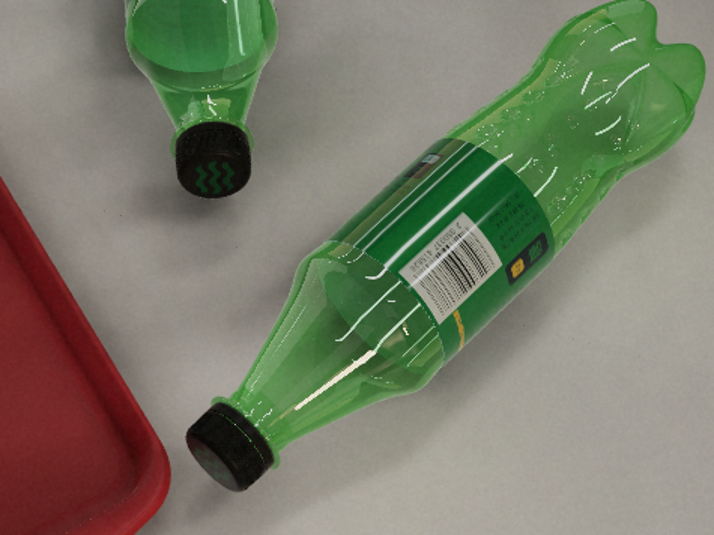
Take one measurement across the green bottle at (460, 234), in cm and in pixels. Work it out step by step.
Real span ≈ 6.1 cm
Edge pixels: (400, 171), (518, 294)
Apparent span = sqrt((518 - 400)^2 + (294 - 171)^2) = 170 px
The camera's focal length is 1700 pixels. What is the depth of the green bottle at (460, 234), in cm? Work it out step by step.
Distance from the camera = focal length * real span / apparent span = 1700 * 6.1 / 170 = 61.0 cm
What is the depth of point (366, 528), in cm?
59.3
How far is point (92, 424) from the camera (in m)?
0.626
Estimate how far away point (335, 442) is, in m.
0.614
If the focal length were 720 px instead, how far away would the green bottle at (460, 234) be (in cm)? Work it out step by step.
Distance from the camera = focal length * real span / apparent span = 720 * 6.1 / 170 = 25.8 cm
